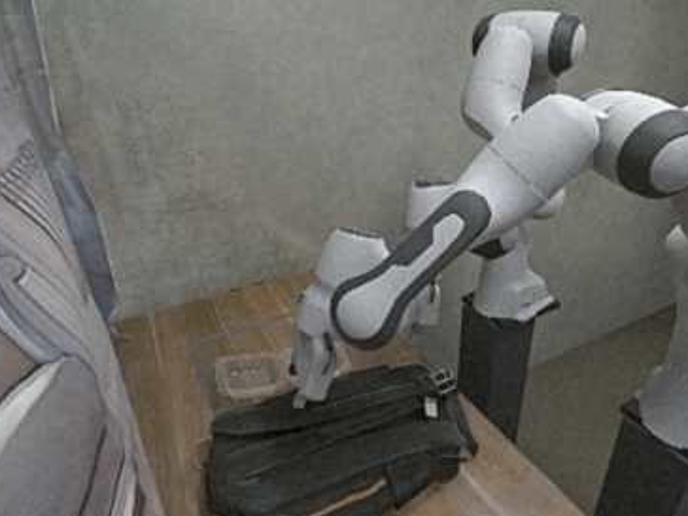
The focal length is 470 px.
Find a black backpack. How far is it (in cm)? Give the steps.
Pixel: (380, 443)
Edge pixels: (204, 503), (466, 418)
Apparent span = √((466 − 204)² + (503 − 418)²) = 275 px
Physical span ≈ 48.3 cm
Distance = focal length × physical span ÷ apparent span = 470 × 48.3 ÷ 275 = 82.5 cm
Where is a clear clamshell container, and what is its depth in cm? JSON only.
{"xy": [246, 382], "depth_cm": 105.4}
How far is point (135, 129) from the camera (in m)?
1.17
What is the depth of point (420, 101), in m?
1.51
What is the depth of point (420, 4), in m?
1.39
